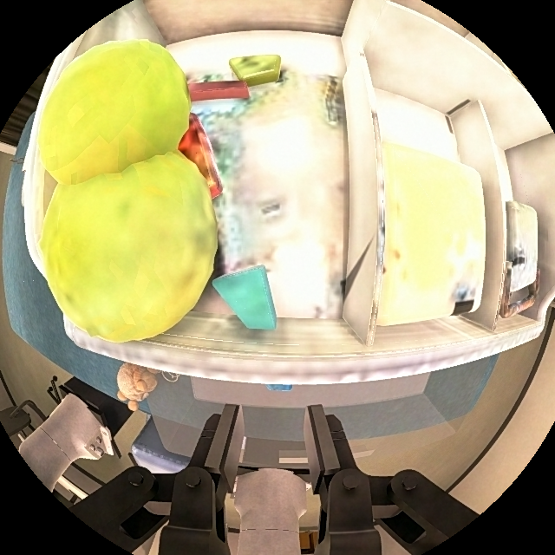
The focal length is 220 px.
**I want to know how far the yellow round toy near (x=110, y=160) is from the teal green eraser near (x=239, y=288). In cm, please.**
4.3

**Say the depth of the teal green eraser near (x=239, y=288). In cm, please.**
5.6

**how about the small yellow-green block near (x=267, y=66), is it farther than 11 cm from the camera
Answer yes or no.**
no

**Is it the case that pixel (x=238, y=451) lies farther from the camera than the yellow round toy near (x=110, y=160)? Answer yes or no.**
yes

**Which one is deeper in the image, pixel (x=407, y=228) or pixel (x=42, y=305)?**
pixel (x=42, y=305)

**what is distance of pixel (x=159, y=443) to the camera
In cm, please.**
35.0

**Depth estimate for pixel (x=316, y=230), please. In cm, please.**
6.7

